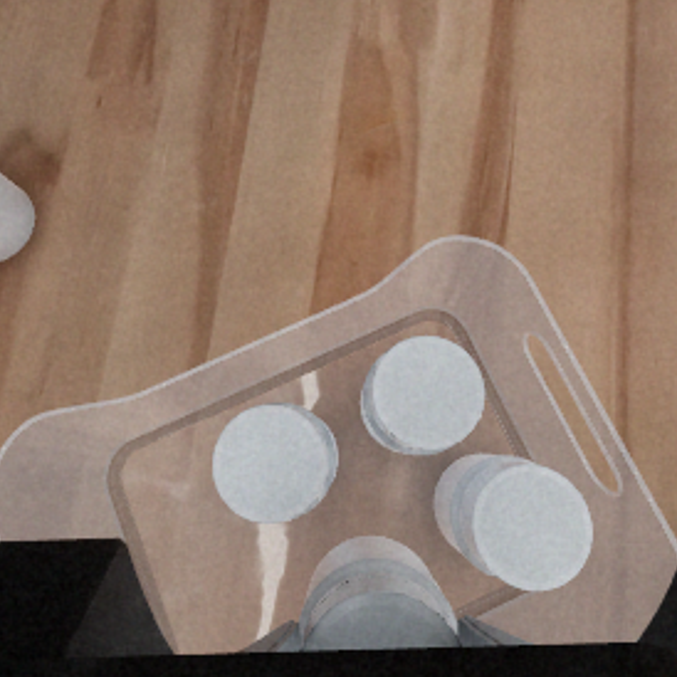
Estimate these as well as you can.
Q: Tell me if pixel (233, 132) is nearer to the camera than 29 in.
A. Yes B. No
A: A
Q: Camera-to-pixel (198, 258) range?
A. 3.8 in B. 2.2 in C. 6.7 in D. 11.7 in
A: D
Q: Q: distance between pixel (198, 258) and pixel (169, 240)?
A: 0.7 in.
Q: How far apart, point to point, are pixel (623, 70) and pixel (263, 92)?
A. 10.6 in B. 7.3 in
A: B
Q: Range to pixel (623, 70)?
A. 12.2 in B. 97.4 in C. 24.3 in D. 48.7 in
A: A
